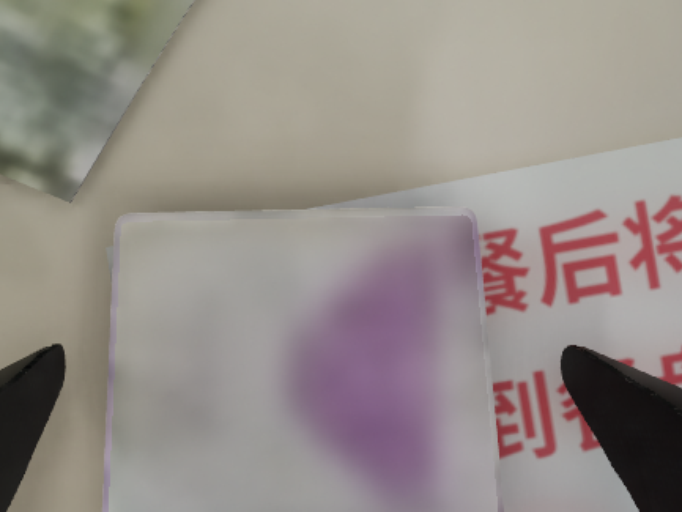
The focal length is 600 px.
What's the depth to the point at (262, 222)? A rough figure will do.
10 centimeters

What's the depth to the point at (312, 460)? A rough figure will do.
11 centimeters

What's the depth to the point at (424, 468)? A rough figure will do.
11 centimeters

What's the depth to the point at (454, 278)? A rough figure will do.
11 centimeters

